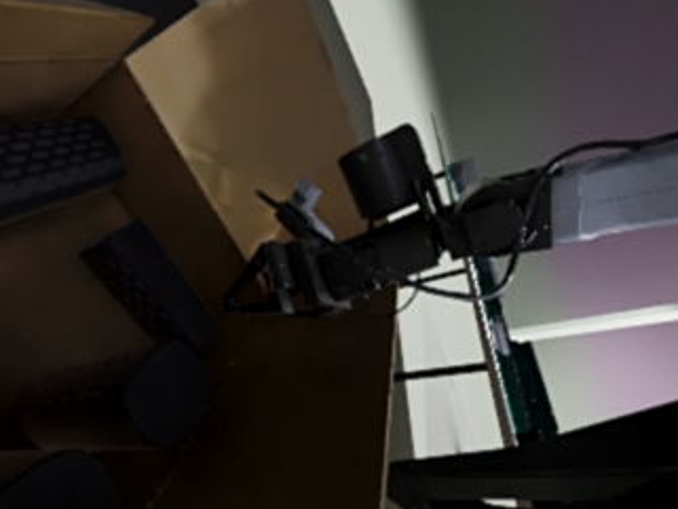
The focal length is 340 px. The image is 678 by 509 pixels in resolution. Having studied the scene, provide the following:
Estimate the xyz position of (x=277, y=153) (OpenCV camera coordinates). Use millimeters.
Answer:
(-95, -140, 500)

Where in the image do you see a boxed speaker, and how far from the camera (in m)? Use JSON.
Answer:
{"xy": [140, 417], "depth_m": 0.260}

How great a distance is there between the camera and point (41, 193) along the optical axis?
0.36m

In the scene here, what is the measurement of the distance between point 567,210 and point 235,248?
1.442 feet

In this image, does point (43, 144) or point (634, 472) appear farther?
point (43, 144)

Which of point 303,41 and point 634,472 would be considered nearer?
point 634,472

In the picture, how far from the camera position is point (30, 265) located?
386 millimetres

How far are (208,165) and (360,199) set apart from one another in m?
0.30

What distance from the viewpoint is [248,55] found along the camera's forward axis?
454 mm

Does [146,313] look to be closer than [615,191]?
No

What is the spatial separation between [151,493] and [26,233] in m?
0.36

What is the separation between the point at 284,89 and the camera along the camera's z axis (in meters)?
0.47

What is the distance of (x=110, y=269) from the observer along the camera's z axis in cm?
42.1

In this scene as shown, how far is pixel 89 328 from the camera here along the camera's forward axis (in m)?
0.42

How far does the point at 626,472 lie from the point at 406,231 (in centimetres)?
24.0

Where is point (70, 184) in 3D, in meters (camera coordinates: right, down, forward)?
(-0.336, -0.084, 0.394)

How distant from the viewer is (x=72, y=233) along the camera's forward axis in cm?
45.0

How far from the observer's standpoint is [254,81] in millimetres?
465
